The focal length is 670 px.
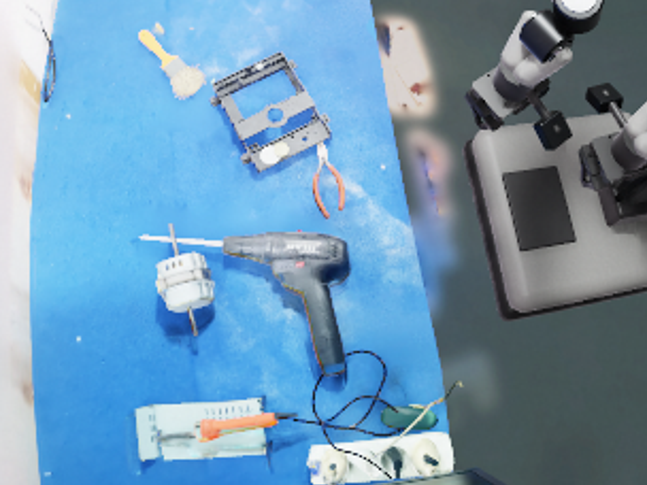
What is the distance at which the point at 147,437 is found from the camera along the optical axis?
0.91 metres

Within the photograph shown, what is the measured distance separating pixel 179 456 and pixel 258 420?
0.14 m

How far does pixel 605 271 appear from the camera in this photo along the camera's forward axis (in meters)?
1.53

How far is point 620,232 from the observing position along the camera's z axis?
1553mm

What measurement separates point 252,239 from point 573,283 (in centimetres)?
90.3

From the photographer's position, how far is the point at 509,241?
155.3 centimetres

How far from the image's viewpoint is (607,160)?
0.87m

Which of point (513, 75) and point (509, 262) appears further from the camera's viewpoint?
point (509, 262)

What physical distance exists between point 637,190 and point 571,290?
28.6 cm

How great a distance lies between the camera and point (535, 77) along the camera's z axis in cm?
81.4

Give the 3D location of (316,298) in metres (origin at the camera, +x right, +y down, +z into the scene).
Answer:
(-0.010, 0.078, 0.929)

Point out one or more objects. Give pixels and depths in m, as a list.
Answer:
- silver electric motor (181, 277): 0.907 m
- orange soldering iron (230, 426): 0.893 m
- orange handled brush (179, 71): 1.059 m
- slotted metal plate (152, 415): 0.923 m

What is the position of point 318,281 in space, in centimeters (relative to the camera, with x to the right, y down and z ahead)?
(-0.7, 5.5, 93.6)

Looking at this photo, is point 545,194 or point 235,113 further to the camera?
point 545,194

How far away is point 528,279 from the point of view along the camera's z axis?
4.997 feet

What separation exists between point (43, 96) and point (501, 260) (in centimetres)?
108.6

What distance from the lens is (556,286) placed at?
59.79 inches

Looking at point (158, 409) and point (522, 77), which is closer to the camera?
point (522, 77)
